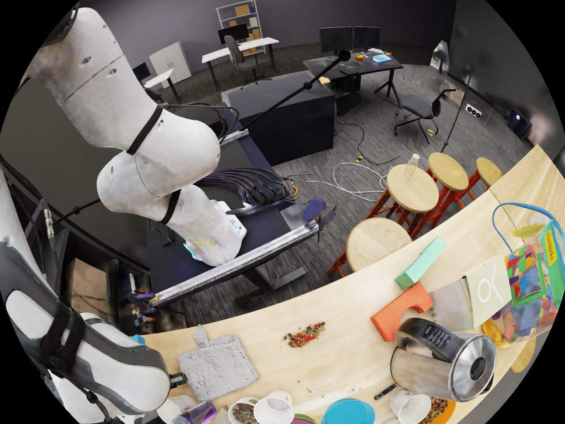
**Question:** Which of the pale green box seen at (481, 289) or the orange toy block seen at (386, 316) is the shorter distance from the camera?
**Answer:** I'd say the pale green box.

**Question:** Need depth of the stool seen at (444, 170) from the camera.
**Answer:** Depth: 984 millimeters.

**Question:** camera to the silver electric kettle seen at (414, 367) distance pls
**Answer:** It's 241 millimeters away.

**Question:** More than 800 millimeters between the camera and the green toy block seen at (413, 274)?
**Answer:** No.

